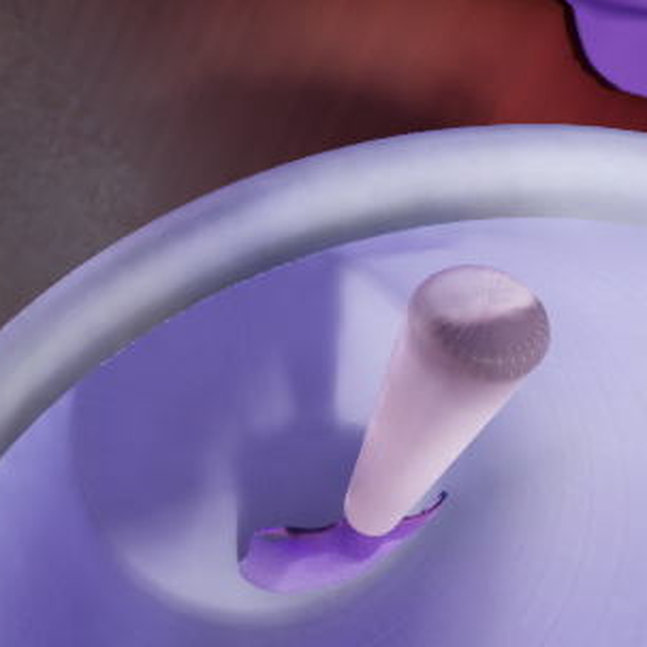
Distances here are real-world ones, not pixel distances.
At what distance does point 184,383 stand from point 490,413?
0.156 m

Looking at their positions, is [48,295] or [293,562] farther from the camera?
[293,562]

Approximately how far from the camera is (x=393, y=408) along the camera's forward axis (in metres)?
0.144

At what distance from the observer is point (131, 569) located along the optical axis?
0.272 meters

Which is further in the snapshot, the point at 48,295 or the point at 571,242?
the point at 571,242

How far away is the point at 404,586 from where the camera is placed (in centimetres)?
28.5

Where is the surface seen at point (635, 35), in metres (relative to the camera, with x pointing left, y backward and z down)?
(-0.109, -0.286, -0.104)

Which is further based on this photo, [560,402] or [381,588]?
[381,588]

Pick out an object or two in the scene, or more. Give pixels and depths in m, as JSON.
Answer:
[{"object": "purple pink pointed trowel", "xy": [639, 11], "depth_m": 0.290}, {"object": "purple pink scoop", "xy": [443, 393], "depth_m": 0.129}]

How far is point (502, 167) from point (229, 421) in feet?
0.638

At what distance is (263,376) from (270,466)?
0.126 feet

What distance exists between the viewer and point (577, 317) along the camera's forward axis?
185 millimetres

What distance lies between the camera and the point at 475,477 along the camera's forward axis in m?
0.277

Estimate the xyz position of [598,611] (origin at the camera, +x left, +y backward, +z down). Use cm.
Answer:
(-7.7, -21.5, 8.4)

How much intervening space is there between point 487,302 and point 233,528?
0.193m

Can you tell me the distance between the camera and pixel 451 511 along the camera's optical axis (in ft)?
0.939

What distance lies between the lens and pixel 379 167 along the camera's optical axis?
9.6 cm

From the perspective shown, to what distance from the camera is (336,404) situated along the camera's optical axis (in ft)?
0.936
